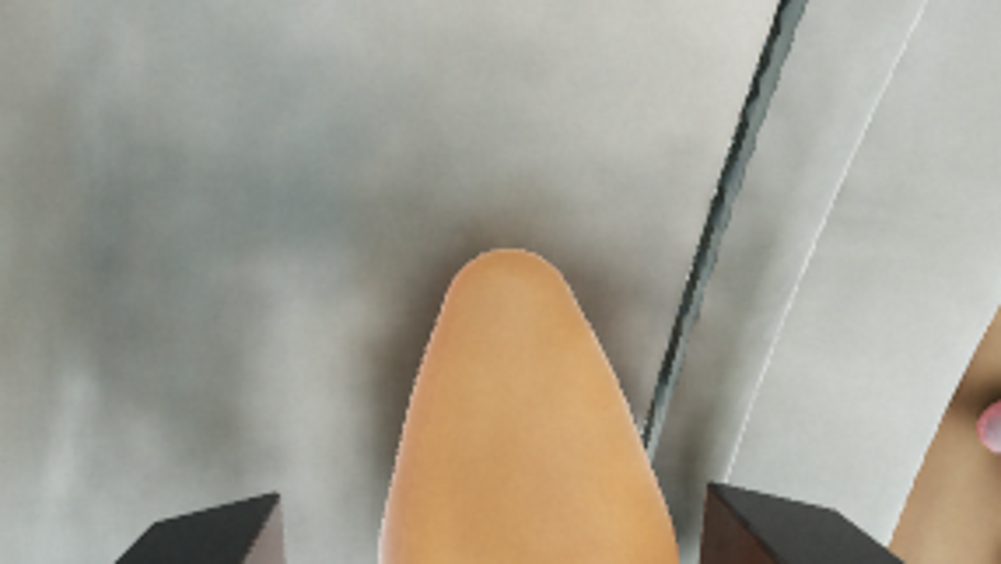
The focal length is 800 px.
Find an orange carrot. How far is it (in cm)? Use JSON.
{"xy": [491, 523], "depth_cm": 7.5}
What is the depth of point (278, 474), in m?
0.110
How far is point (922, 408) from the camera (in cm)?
10.6
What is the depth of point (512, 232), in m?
0.092
